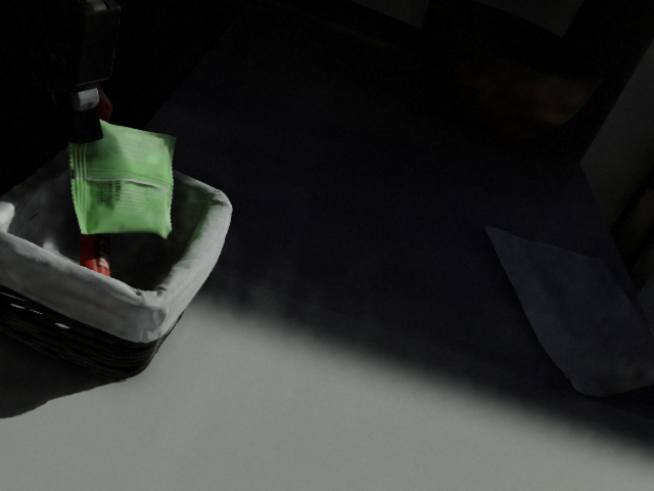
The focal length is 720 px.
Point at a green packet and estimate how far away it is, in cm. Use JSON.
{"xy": [124, 179], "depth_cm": 54.0}
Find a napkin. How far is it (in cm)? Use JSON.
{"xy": [594, 355], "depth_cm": 76.8}
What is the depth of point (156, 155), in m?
0.57
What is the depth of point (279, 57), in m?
1.19
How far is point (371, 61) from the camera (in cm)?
133.1
